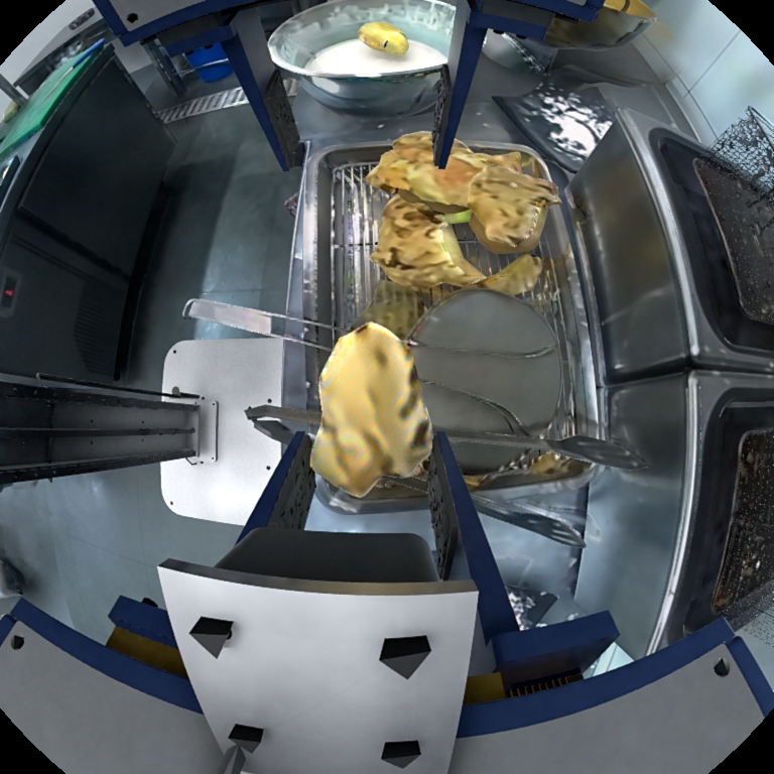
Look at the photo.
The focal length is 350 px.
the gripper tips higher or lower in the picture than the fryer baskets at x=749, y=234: lower
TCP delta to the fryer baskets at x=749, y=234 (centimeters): right: 39.7 / up: 15.8 / forward: 12.8
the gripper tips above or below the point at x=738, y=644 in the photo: above
